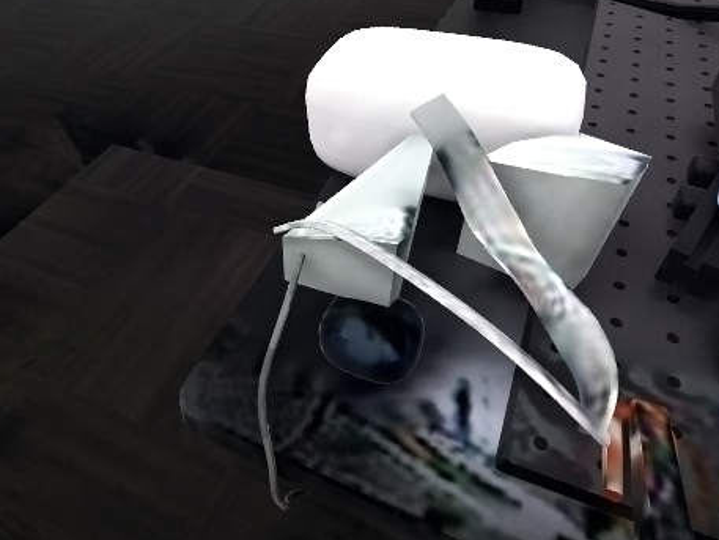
The camera sees the white rounded cylinder located at <483, 103> at a depth of 280 mm.
The estimated depth of the spot at <321, 487> from the camera is 242 mm.
The spot at <115, 400> has a depth from the camera of 1174 mm.
